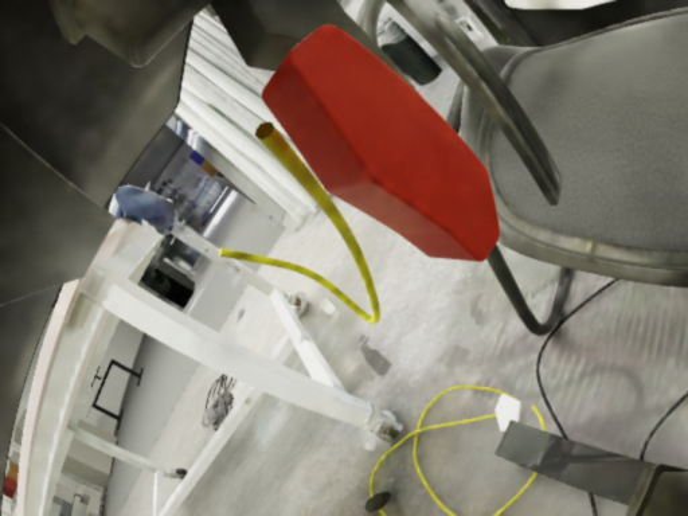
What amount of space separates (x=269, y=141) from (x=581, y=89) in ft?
1.170

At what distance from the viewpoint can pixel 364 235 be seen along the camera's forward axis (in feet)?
4.827

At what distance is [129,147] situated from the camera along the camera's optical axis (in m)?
0.175

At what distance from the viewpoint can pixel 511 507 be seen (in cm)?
43.0

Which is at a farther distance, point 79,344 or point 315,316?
point 315,316

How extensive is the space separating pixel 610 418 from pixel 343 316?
978 mm

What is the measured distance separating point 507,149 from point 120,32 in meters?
0.344

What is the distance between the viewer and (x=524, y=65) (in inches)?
14.42

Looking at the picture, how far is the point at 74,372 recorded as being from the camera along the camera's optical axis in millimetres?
434

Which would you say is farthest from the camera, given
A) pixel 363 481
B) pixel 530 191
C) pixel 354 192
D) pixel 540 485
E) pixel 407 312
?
pixel 407 312

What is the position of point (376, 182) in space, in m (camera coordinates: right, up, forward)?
(0.007, 0.016, 0.068)

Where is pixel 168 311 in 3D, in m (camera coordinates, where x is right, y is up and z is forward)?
(-0.308, -0.093, 0.511)

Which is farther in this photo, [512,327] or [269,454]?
[269,454]

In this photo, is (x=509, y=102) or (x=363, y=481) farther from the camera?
(x=363, y=481)

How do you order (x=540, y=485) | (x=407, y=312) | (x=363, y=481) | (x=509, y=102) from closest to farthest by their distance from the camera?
(x=509, y=102), (x=540, y=485), (x=363, y=481), (x=407, y=312)

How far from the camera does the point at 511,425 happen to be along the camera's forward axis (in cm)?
47.8

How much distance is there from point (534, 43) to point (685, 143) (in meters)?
0.434

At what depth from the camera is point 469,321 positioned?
78.3 cm

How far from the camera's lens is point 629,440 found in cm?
33.9

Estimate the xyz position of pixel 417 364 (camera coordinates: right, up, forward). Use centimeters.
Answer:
(19.9, -29.0, 83.6)

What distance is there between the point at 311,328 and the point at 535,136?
4.343 ft

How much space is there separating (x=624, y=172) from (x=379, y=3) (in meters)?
0.323

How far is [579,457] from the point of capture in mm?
349
